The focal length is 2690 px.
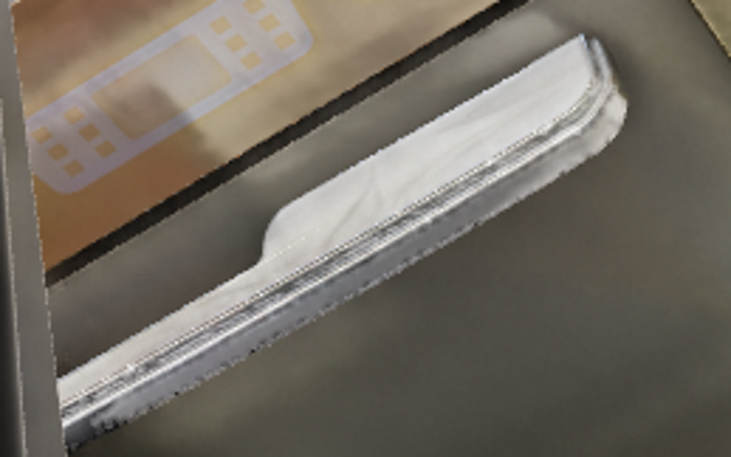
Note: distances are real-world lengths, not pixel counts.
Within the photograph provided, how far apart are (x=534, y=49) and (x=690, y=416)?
0.180 meters

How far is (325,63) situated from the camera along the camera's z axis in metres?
0.819

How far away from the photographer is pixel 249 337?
840 millimetres

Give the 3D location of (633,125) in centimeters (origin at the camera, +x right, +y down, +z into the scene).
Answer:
(8.5, -3.3, 85.9)

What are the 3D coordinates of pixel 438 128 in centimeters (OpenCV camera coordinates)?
(2.3, -3.1, 83.9)

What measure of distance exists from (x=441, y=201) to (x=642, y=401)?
0.508ft

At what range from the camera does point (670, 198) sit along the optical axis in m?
0.882

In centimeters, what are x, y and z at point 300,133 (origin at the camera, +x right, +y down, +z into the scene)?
(-2.0, -2.9, 84.0)

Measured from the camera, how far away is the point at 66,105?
81.3cm

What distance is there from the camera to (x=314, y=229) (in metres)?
0.840

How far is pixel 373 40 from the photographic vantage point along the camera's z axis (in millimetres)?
817

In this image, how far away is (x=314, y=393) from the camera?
912mm

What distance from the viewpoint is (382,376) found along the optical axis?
0.912 m

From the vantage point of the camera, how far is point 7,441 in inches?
9.01
